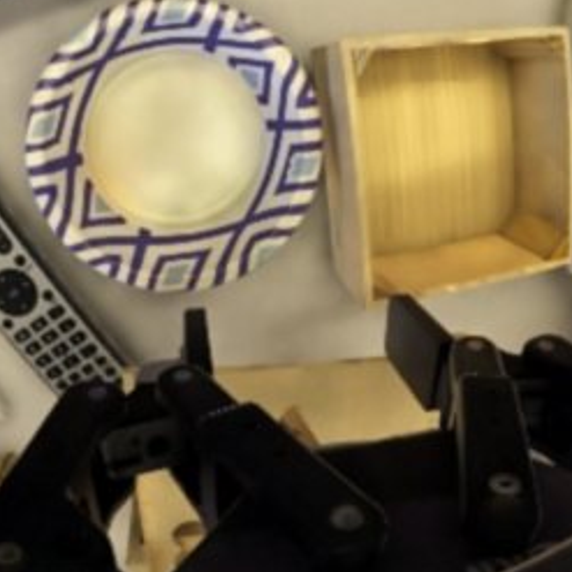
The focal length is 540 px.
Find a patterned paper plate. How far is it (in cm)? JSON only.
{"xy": [172, 144], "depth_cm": 29.5}
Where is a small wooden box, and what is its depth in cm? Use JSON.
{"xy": [462, 204], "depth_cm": 31.3}
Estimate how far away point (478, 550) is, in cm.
6.1
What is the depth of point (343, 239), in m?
0.286
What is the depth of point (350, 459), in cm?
8.7
